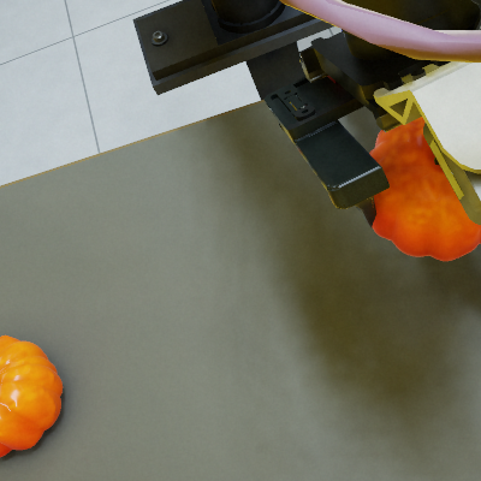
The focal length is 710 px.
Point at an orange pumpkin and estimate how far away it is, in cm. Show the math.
Pixel: (18, 397)
Edge pixels: (10, 336), (10, 450)
Size in the image = 450 - 336 = 114 px
Physical size ≈ 7.9 cm
Distance from the camera = focal length * physical size / size in the image = 710 * 7.9 / 114 = 49.2 cm
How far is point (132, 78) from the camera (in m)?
1.724
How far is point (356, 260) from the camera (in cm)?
53.1
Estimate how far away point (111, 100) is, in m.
1.700
